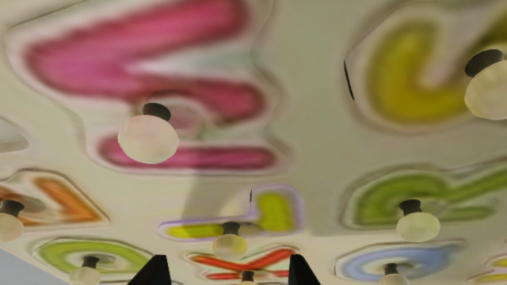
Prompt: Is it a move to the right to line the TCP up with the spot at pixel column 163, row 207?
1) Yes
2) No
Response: 2) No

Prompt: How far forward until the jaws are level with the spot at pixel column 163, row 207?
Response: 0.3 inches

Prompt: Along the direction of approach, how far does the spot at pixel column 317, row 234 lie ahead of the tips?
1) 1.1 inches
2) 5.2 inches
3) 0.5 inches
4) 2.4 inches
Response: 3) 0.5 inches

